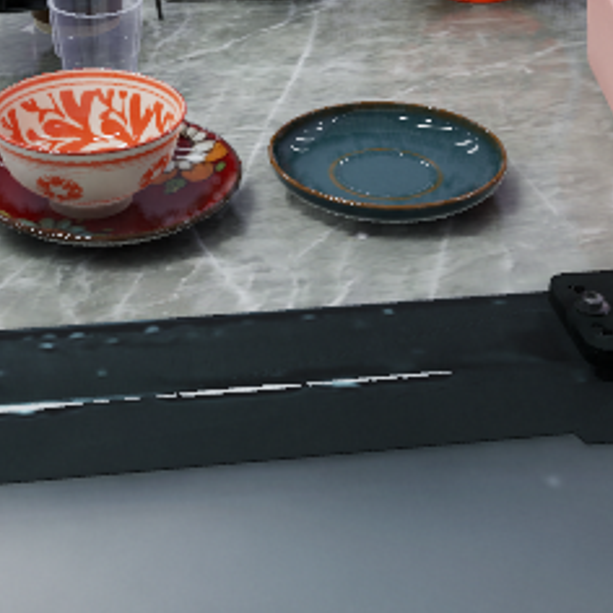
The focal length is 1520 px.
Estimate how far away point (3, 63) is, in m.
1.095
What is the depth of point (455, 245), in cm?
84.6
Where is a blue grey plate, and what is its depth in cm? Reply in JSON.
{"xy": [429, 164], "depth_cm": 91.7}
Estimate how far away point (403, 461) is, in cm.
67.2
